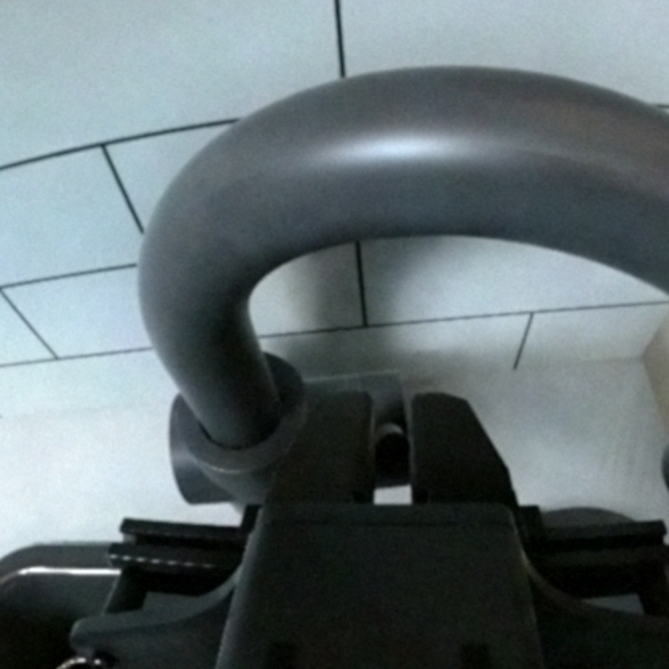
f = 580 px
From where the picture was taken, the surface at (32, 51) is about 9 cm away.
In the real scene, the surface at (67, 307) and the faucet at (478, 154) are separated by 13 cm, point to point.
The camera is separated from the faucet at (478, 154) by 5 cm.
Looking through the camera, the surface at (387, 361) is about 18 cm away.
For the surface at (67, 307) versus the surface at (302, 492), the deeper object is the surface at (67, 307).
The z-distance from the camera to the surface at (653, 593) is 8 cm.
From the lens, the surface at (72, 95) is about 10 cm away.
